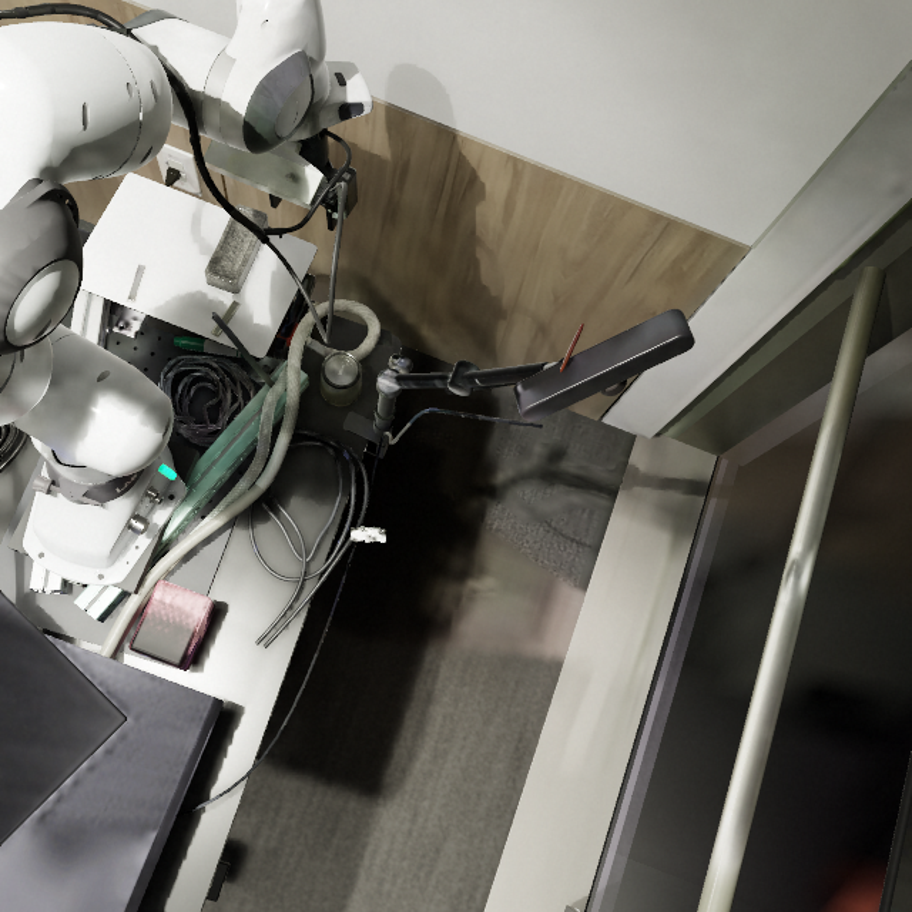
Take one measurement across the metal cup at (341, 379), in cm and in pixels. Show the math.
Physical size ≈ 5.7 cm
Edges: (320, 379), (361, 379)
Apparent size = 361 − 320 = 41 px
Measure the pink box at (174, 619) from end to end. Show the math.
Physical size ≈ 9.4 cm
Edges: (157, 660), (188, 589)
Apparent size = √((188 − 157)² + (660 − 589)²) = 77 px
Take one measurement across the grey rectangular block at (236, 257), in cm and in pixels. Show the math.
Physical size ≈ 5.6 cm
Edges: (215, 248), (252, 265)
Apparent size = √((252 − 215)² + (265 − 248)²) = 41 px
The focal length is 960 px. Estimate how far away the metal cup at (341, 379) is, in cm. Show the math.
Distance from the camera = focal length × physical size / apparent size = 960 × 5.7 / 41 = 133.5 cm
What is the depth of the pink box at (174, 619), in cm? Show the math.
Distance from the camera = focal length × physical size / apparent size = 960 × 9.4 / 77 = 117.2 cm
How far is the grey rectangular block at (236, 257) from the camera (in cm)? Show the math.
Distance from the camera = focal length × physical size / apparent size = 960 × 5.6 / 41 = 131.1 cm
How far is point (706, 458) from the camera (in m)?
2.38
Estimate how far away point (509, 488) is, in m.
2.30
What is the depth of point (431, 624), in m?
2.19
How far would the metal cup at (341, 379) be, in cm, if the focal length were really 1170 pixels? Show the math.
Distance from the camera = focal length × physical size / apparent size = 1170 × 5.7 / 41 = 162.7 cm
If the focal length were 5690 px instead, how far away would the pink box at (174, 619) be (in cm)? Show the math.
Distance from the camera = focal length × physical size / apparent size = 5690 × 9.4 / 77 = 694.6 cm
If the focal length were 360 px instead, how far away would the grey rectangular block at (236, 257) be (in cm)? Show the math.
Distance from the camera = focal length × physical size / apparent size = 360 × 5.6 / 41 = 49.2 cm
